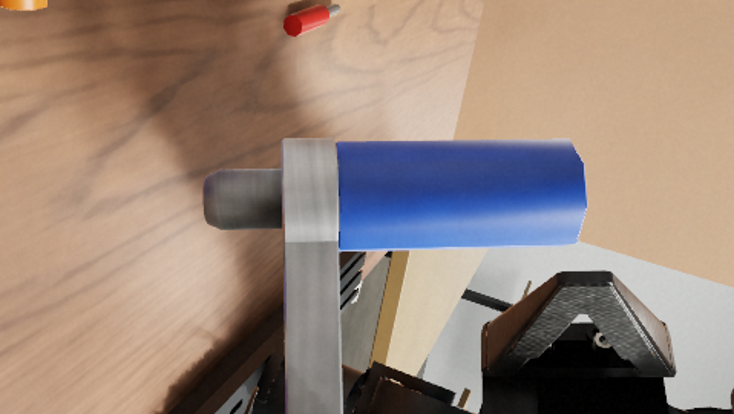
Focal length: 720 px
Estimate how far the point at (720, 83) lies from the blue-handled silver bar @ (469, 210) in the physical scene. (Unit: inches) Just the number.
34.1

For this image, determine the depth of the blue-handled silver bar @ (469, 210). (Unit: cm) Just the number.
9.1

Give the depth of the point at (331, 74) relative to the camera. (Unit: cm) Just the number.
50.6

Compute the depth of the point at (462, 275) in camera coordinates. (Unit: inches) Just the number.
62.9

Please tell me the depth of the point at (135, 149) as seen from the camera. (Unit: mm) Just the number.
315

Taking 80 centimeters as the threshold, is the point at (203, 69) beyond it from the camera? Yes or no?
No

